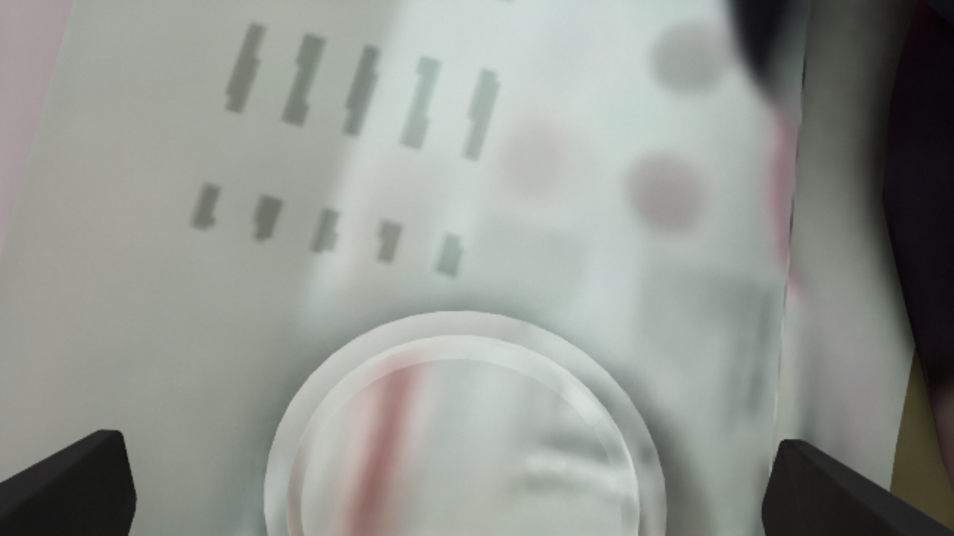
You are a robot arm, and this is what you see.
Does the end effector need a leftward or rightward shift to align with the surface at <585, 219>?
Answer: I'd say right.
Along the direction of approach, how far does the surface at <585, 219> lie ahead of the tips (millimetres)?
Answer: Close to 62mm.
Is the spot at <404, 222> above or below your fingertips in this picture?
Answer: The spot at <404, 222> appears above the fingertips in the picture.
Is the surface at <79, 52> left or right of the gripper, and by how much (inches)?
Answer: Roughly 3.1in to the left.
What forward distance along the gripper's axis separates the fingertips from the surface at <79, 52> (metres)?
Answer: Estimated 0.086m.
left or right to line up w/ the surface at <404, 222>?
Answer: Looks like left.
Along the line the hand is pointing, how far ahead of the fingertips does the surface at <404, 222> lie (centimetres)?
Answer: Close to 6.2cm.
